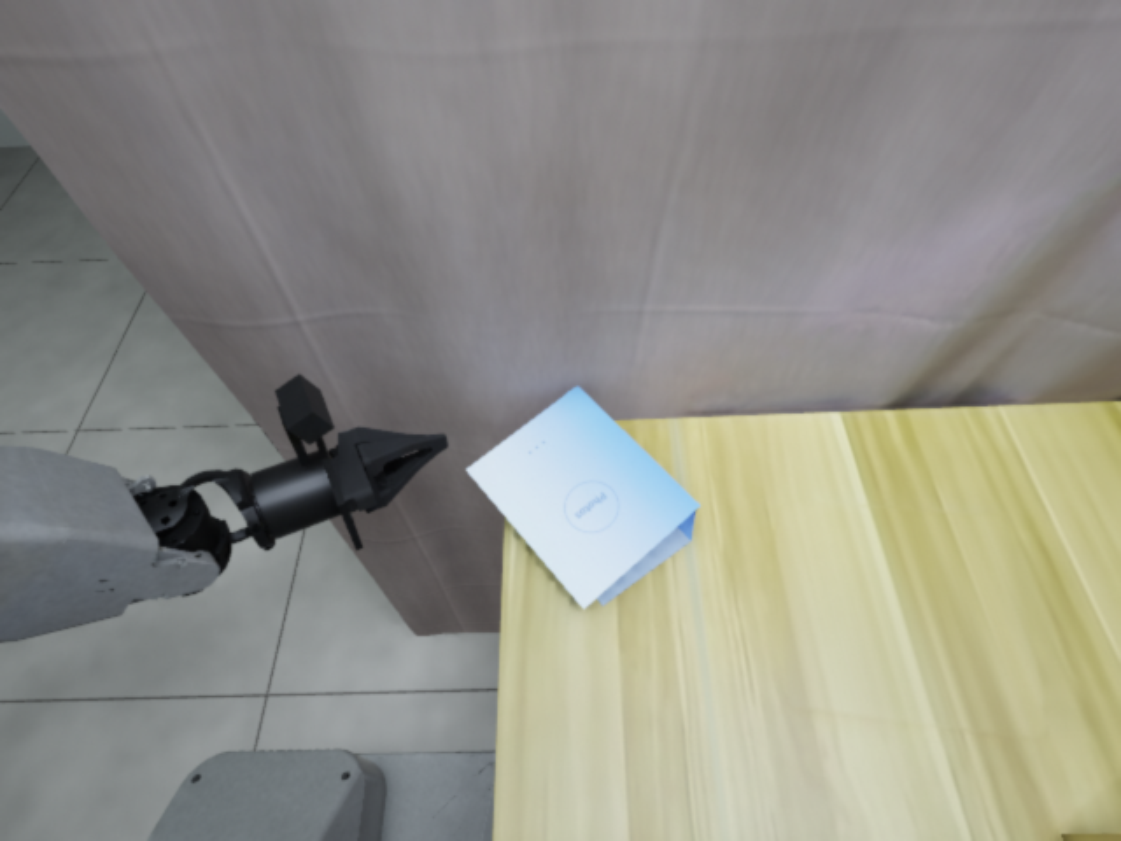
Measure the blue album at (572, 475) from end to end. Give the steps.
Real size ≈ 15.9 cm
Opposite edges: (527, 422), (651, 569)
Size in the image = √((651 − 527)² + (569 − 422)²) = 192 px
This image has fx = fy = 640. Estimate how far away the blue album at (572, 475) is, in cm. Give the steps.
Distance = focal length × real size / size in the image = 640 × 15.9 / 192 = 53.0 cm
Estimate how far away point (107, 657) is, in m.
1.216
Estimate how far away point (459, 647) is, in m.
1.204
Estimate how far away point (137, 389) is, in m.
1.581
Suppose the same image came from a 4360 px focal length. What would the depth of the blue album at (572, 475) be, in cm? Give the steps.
Distance = focal length × real size / size in the image = 4360 × 15.9 / 192 = 361.1 cm
